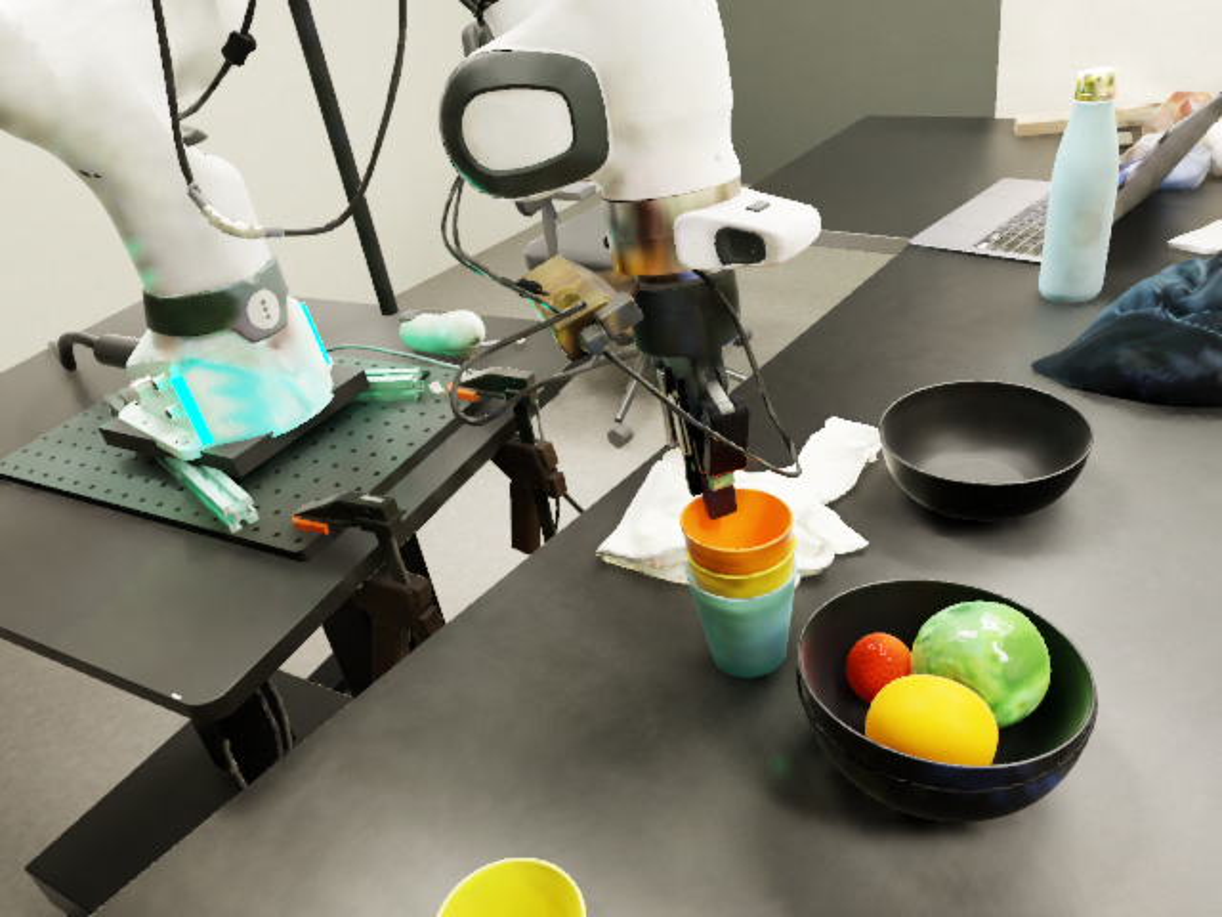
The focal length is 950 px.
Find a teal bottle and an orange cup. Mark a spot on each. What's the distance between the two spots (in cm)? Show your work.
Teal bottle: pixel (1066, 237), depth: about 107.8 cm
Orange cup: pixel (768, 539), depth: about 69.2 cm
Gap in the image plane: about 50.9 cm
Depth gap = 107.8 - 69.2 = 38.6 cm
Straight-line distance = sqrt(gap in the image plane^2 + depth gap^2) = sqrt(50.9^2 + 38.6^2) = 63.9 cm
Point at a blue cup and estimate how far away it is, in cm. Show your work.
Position in the image: (751, 639)
Edges: (700, 620), (790, 617)
Size in the image = sqrt((790 - 700)^2 + (620 - 617)^2) = 90 px
Real size: about 6.3 cm
Distance from the camera = focal length * real size / size in the image = 950 * 6.3 / 90 = 66.5 cm
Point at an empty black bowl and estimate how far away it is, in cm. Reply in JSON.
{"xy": [967, 463], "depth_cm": 87.3}
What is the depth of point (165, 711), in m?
1.85
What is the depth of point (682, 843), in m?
0.59
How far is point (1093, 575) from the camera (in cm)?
73.1
